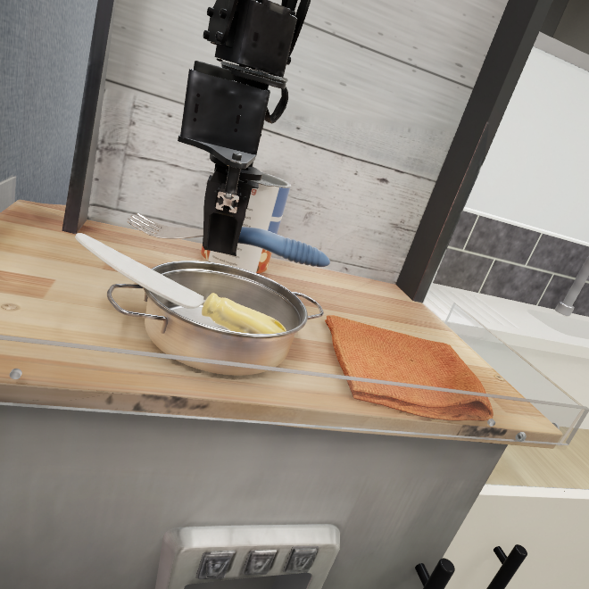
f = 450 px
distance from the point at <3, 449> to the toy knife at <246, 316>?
0.141 meters or so.
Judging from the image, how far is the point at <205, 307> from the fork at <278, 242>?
About 0.074 meters, straight-line.
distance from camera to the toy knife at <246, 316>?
It's 0.259 meters away.
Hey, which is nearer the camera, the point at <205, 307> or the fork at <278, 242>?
Should be the point at <205, 307>.
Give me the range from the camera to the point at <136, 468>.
I'd say 0.253 meters.
